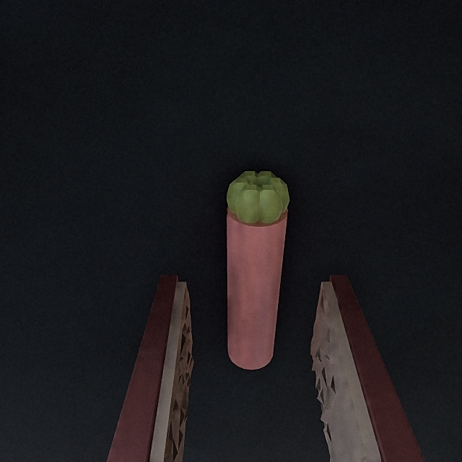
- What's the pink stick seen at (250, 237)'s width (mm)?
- Roughly 12 millimetres.
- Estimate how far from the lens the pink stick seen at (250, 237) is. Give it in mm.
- Roughly 91 millimetres.
